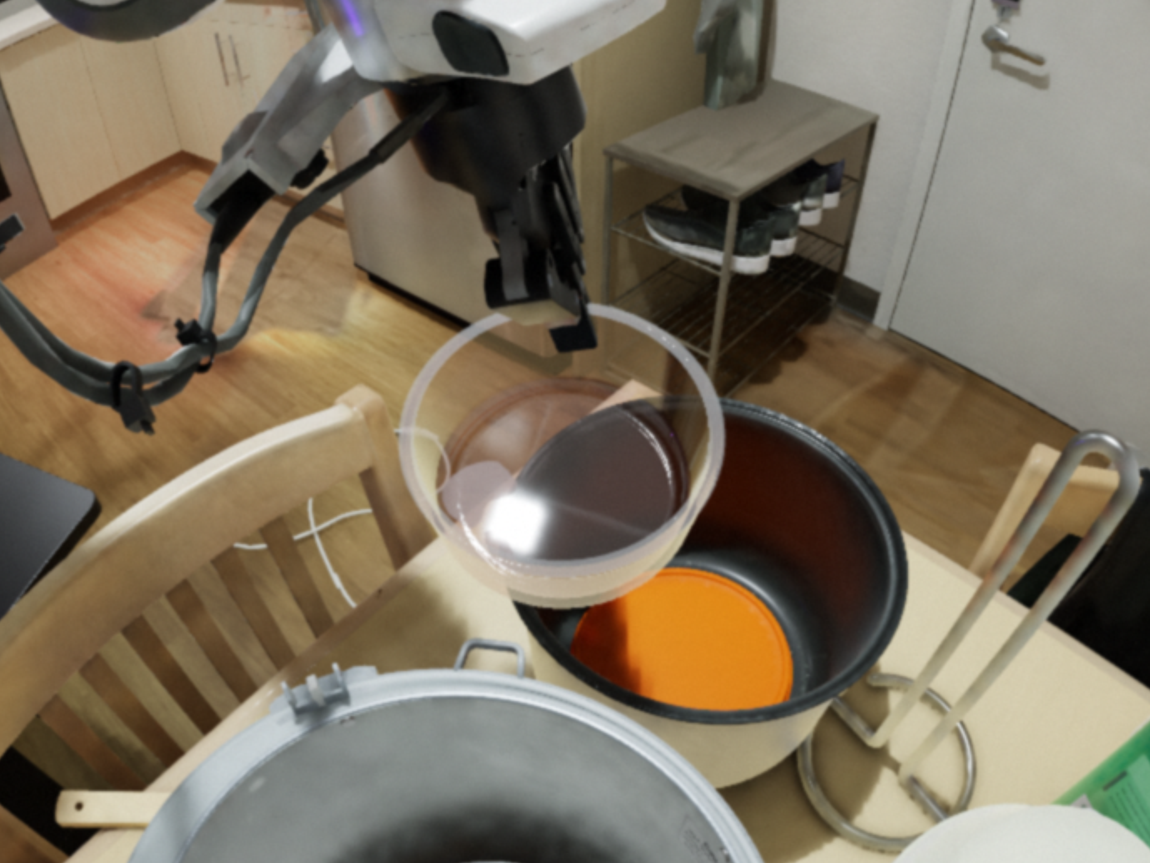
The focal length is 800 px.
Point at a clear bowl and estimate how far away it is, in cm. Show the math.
Position in the image: (571, 491)
Edge pixels: (478, 580), (635, 315)
Size in the image = √((635 - 478)² + (580 - 315)²) = 308 px
Real size ≈ 15.3 cm
Distance from the camera = focal length × real size / size in the image = 800 × 15.3 / 308 = 39.7 cm
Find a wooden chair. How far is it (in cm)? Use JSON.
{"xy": [85, 591], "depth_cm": 50.1}
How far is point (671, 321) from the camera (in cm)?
210.6
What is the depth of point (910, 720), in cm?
53.2
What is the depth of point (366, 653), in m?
0.57
